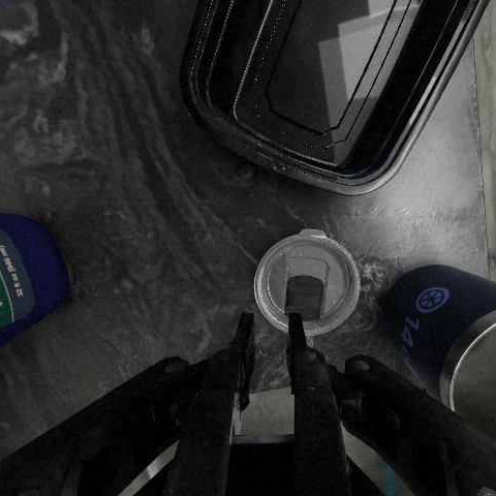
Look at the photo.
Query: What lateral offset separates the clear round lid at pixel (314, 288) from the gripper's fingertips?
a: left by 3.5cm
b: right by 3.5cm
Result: b
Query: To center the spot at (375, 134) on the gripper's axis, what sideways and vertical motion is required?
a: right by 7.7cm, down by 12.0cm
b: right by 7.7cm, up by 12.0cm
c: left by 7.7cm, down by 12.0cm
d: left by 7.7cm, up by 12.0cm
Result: b
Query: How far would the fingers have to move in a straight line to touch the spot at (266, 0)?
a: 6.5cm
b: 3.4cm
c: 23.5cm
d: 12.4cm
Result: c
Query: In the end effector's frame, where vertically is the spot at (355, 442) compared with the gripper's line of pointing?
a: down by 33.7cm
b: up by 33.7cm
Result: a
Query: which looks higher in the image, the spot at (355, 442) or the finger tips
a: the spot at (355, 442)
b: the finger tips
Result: b
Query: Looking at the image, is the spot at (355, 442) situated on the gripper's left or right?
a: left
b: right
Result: b
